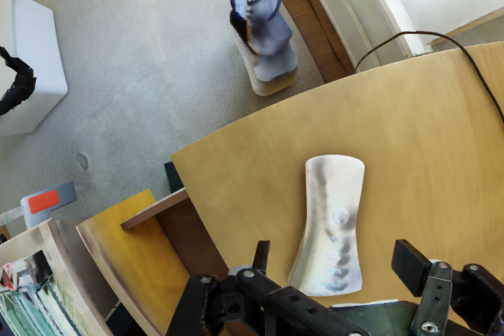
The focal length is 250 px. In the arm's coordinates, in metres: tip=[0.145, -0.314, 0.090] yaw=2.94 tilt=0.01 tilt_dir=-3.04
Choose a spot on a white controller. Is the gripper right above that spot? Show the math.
White controller: pixel (335, 182)
Going straight down, the gripper lands at: (325, 234)
Error right in the image ≈ 0.005 m
Error up in the image ≈ 0.040 m
Image right, in the arm's axes = (cos(yaw), sin(yaw)) = (cos(2.94), sin(2.94)) = (-0.980, 0.200)
Image up, in the arm's axes = (-sin(yaw), cos(yaw)) = (-0.200, -0.980)
Move = error right · image right + error up · image up = 0.005 · (-0.980, 0.200) + 0.040 · (-0.200, -0.980) = (-0.013, -0.038) m
Goal = tip + move = (0.145, -0.314) + (-0.013, -0.038) = (0.132, -0.352) m
Length of the move = √((-0.013)² + (-0.038)²) = 0.040 m
Lined up (within 0.02 m)? 0.040 ≥ 0.02, so no
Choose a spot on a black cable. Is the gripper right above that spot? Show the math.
Black cable: pixel (502, 116)
Going straight down, the gripper lands at: (325, 234)
Error right in the image ≈ 0.193 m
Error up in the image ≈ 0.114 m
Image right, in the arm's axes = (cos(yaw), sin(yaw)) = (cos(2.94), sin(2.94)) = (-0.980, 0.200)
Image up, in the arm's axes = (-sin(yaw), cos(yaw)) = (-0.200, -0.980)
Move = error right · image right + error up · image up = 0.193 · (-0.980, 0.200) + 0.114 · (-0.200, -0.980) = (-0.212, -0.073) m
Goal = tip + move = (0.145, -0.314) + (-0.212, -0.073) = (-0.067, -0.387) m
Length of the move = √((-0.212)² + (-0.073)²) = 0.224 m
Lined up (within 0.02 m)? 0.224 ≥ 0.02, so no
